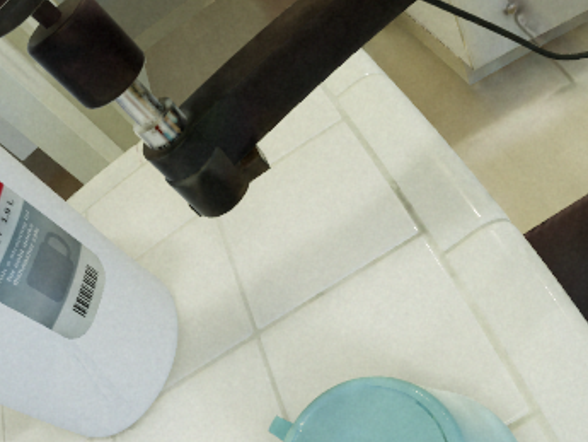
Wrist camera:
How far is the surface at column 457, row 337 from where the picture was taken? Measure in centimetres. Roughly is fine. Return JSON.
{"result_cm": 25}
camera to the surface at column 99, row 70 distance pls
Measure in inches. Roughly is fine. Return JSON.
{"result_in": 6}
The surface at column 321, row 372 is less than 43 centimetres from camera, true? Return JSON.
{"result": true}
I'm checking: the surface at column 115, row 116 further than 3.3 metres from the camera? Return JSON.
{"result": false}
